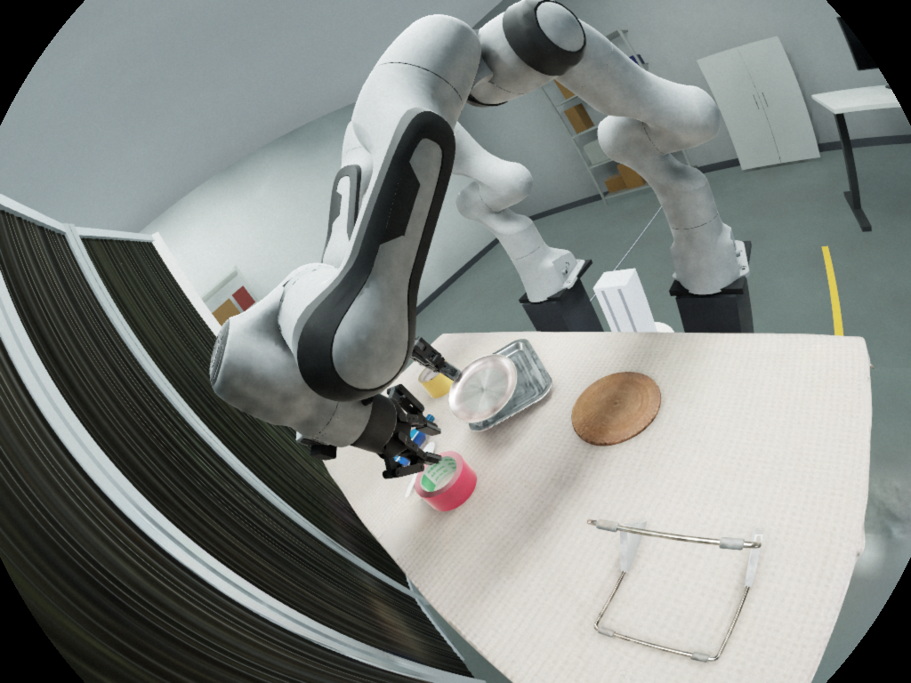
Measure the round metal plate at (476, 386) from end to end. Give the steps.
Real size ≈ 14.2 cm
Edge pixels: (454, 417), (511, 360)
Size in the image = sqrt((511 - 454)^2 + (417 - 360)^2) = 81 px
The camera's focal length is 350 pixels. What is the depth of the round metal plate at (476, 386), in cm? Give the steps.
Depth = focal length * real size / size in the image = 350 * 14.2 / 81 = 61.4 cm
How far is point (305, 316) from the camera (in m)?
0.23
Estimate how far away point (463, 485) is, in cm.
53.8
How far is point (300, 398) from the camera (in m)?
0.31
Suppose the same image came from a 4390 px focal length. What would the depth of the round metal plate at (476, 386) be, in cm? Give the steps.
Depth = focal length * real size / size in the image = 4390 * 14.2 / 81 = 769.6 cm
